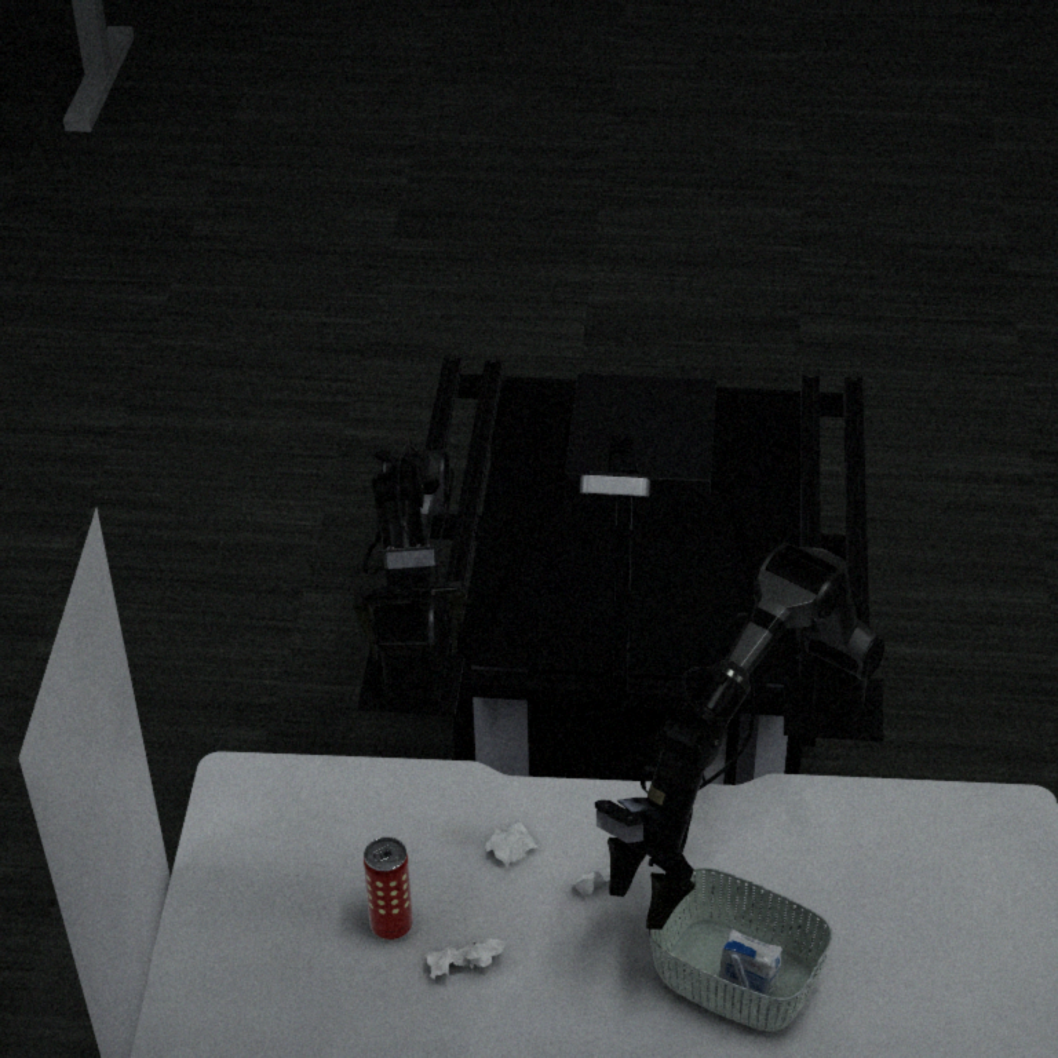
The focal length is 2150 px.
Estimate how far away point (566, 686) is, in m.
3.160
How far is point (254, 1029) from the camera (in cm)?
271.0
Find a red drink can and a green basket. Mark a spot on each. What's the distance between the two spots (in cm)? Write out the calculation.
Red drink can: pixel (393, 898), depth ≈ 274.6 cm
Green basket: pixel (679, 965), depth ≈ 267.2 cm
Difference in the image plane ≈ 36.7 cm
Depth difference = 274.6 − 267.2 = 7.4 cm
Straight-line distance = √(difference in the image plane² + depth difference²) = √(36.7² + 7.4²) = 37.4 cm
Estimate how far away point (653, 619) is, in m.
3.253
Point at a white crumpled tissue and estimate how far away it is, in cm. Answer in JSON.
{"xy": [504, 843], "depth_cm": 290.2}
